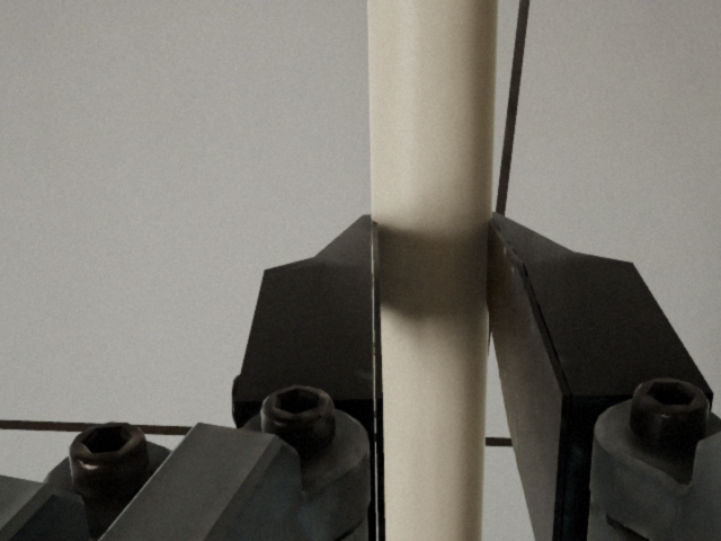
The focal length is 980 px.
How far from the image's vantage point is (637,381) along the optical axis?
7.9cm

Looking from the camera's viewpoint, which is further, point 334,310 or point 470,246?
point 470,246

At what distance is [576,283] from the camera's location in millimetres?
96

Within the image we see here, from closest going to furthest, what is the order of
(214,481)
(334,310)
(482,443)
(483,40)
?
1. (214,481)
2. (334,310)
3. (483,40)
4. (482,443)

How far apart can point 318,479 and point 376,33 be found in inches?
2.58

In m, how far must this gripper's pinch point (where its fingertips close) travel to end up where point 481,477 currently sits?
0.04

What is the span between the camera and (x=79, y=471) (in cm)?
6.4

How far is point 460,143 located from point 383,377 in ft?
0.11

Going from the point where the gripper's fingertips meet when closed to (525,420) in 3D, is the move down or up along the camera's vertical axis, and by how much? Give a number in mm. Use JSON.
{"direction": "down", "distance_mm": 20}

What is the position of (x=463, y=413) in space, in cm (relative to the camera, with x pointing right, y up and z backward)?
(1.4, -1.9, -13.2)

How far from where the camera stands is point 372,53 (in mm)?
118

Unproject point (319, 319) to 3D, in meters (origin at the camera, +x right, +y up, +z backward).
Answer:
(-0.004, -0.005, -0.091)

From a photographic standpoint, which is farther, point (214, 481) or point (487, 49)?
point (487, 49)

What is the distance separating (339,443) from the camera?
70 mm

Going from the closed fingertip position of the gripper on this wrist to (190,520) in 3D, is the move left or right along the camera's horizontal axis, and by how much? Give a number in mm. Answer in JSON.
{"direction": "left", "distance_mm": 18}

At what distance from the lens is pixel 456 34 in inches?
4.42

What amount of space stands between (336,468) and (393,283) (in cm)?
6.0

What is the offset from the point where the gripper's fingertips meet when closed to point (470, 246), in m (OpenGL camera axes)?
(0.004, -0.002, 0.013)

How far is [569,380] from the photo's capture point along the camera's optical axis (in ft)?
0.26

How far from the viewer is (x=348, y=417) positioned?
73 mm

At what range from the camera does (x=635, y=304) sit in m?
0.09

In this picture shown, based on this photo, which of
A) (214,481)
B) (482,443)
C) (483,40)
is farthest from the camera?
(482,443)

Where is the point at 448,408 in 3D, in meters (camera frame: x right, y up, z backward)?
(0.012, -0.019, -0.131)

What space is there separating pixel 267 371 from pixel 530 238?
4.4 centimetres

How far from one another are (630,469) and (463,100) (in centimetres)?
5.9

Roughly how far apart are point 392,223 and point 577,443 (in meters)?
0.05

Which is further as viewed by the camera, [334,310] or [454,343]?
[454,343]
